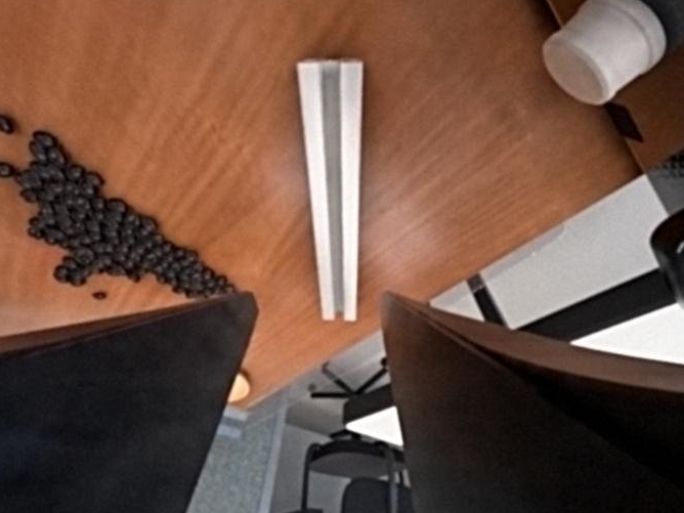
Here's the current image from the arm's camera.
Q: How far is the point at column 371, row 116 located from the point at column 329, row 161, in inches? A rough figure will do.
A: 1 inch
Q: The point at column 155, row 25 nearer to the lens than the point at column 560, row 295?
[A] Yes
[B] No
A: A
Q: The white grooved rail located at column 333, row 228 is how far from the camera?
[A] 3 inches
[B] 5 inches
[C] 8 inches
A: B
